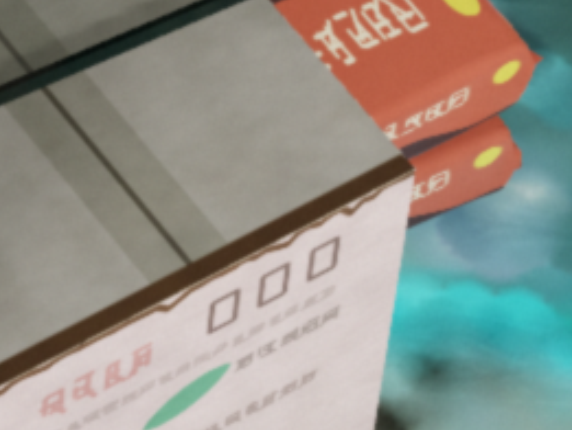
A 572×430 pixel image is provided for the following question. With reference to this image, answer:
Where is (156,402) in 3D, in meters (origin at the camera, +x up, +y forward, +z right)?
(-0.066, 1.812, -0.045)

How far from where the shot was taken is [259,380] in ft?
6.063

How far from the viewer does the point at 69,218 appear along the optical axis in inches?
70.09

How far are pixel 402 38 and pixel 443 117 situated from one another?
0.113 feet

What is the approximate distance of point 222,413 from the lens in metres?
1.849

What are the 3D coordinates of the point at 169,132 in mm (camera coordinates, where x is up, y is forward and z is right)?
(29, 1806, -41)

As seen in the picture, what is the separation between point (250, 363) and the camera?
1834 mm

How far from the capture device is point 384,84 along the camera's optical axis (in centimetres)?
194.4

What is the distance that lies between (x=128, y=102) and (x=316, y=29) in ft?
0.532

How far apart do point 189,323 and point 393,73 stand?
200mm

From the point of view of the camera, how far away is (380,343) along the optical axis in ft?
6.184

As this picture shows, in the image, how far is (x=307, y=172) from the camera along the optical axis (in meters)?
1.800

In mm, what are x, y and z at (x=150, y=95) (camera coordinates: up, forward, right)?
(42, 1815, -48)

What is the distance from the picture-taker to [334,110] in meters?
1.818

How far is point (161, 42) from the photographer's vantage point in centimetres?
183.0
